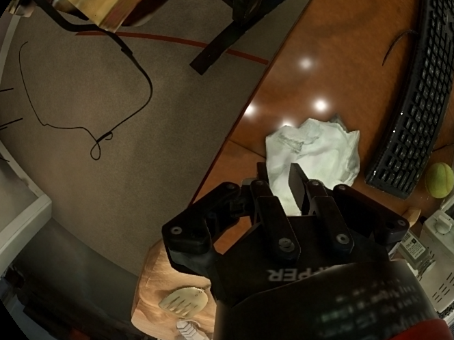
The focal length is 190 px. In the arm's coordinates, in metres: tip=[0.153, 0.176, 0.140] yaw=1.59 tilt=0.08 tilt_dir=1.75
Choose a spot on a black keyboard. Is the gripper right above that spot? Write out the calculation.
Black keyboard: at (417, 145)
Where the gripper would land: (268, 157)
Offset right in the picture ≈ 0.229 m
Offset up in the picture ≈ 0.026 m
Picture right, in the arm's axes = (cos(yaw), sin(yaw)) = (cos(1.59), sin(1.59)) = (-0.019, 1.000)
Picture up, in the arm's axes = (-sin(yaw), cos(yaw)) = (-1.000, -0.019)
Move = offset right × picture right + offset up × picture up = 0.229 × (-0.019, 1.000) + 0.026 × (-1.000, -0.019) = (-0.030, 0.229) m
Target = tip + move = (0.153, 0.176) + (-0.030, 0.229) = (0.123, 0.405) m
Length of the move = √((-0.030)² + 0.229²) = 0.231 m
Lined up (within 0.02 m)? 0.231 ≥ 0.02, so no
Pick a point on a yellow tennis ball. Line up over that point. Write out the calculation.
Yellow tennis ball: at (444, 173)
Where the gripper would land: (268, 157)
Offset right in the picture ≈ 0.302 m
Offset up in the picture ≈ -0.010 m
Picture right, in the arm's axes = (cos(yaw), sin(yaw)) = (cos(1.59), sin(1.59)) = (-0.019, 1.000)
Picture up, in the arm's axes = (-sin(yaw), cos(yaw)) = (-1.000, -0.019)
Move = offset right × picture right + offset up × picture up = 0.302 × (-0.019, 1.000) + (-0.010) × (-1.000, -0.019) = (0.004, 0.302) m
Target = tip + move = (0.153, 0.176) + (0.004, 0.302) = (0.157, 0.478) m
Length of the move = √(0.004² + 0.302²) = 0.302 m
Lined up before moving (within 0.02 m)? 0.302 ≥ 0.02, so no
